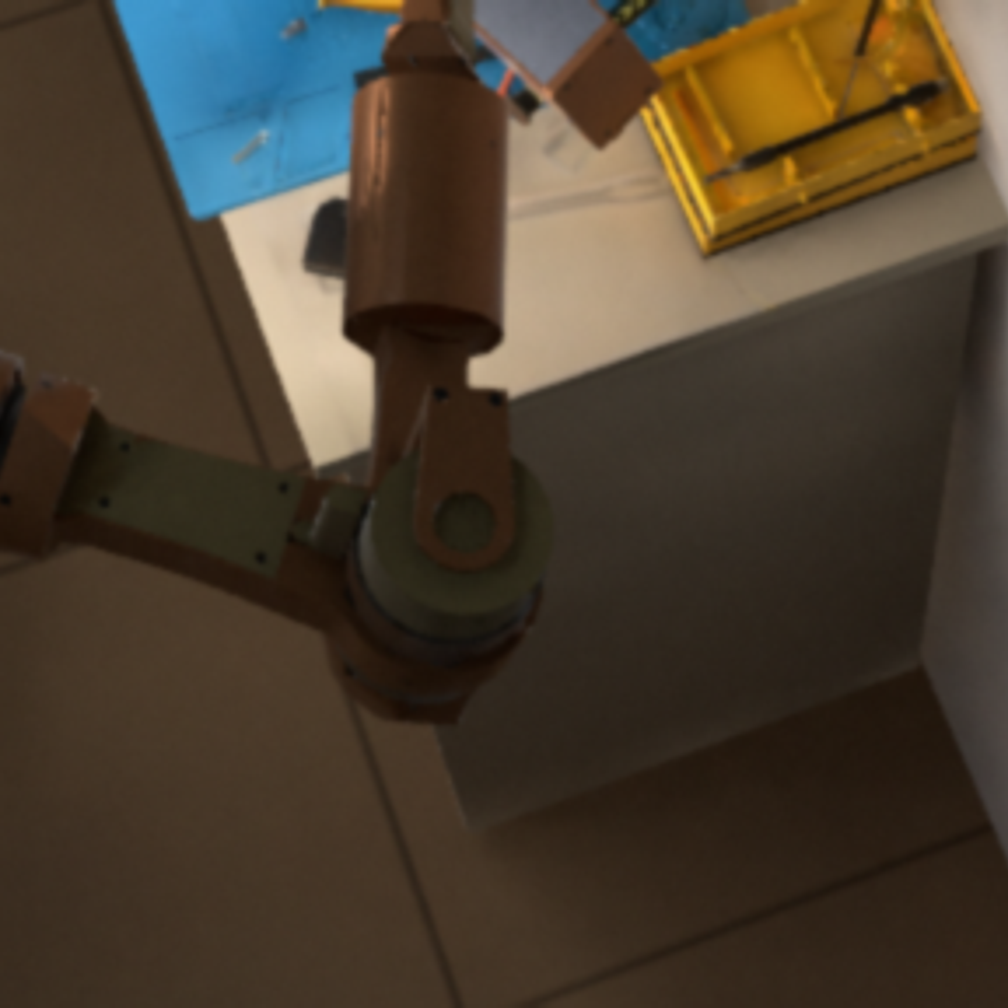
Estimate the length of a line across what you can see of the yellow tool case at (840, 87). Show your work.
Real size ≈ 15.8 cm
Edges: (672, 157), (949, 42)
Apparent size = √((949 − 672)² + (157 − 42)²) = 300 px
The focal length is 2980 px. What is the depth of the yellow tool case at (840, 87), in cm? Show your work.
Distance from the camera = focal length × real size ÷ apparent size = 2980 × 15.8 ÷ 300 = 156.9 cm
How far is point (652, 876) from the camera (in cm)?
214.1
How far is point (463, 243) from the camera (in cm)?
108.9
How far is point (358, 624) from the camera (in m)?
0.986
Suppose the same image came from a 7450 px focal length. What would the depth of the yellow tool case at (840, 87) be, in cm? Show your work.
Distance from the camera = focal length × real size ÷ apparent size = 7450 × 15.8 ÷ 300 = 392.4 cm
